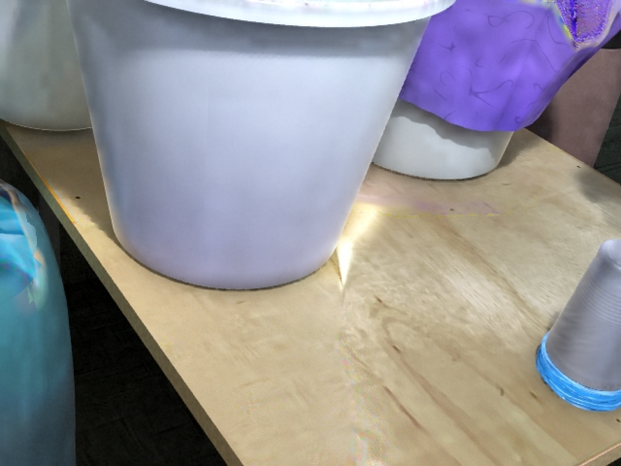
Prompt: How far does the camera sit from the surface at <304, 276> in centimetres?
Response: 67.3

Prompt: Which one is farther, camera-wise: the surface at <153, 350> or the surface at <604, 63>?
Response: surface at <604, 63>

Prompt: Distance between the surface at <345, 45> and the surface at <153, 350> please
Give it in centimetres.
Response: 26.0

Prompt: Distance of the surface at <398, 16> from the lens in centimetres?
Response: 50.4

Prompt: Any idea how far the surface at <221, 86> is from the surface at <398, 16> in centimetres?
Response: 11.9

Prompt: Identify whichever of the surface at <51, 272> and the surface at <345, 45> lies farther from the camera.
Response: surface at <51, 272>

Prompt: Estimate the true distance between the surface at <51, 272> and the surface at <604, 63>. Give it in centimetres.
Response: 78.9

